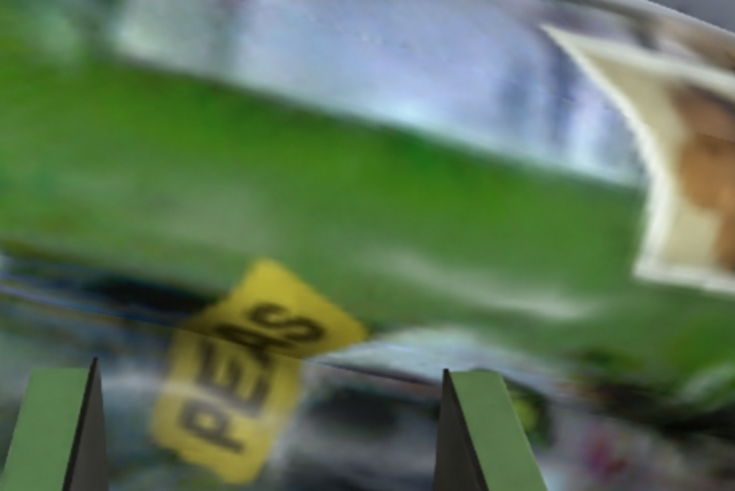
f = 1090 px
For the fingertips to be even with the point at column 497, row 168, the arm must advance 0.9 cm.
In the plane perpendicular to the gripper's axis, the tool must move to align with the point at column 497, row 168 by 2.7 cm to the right and 3.2 cm up.
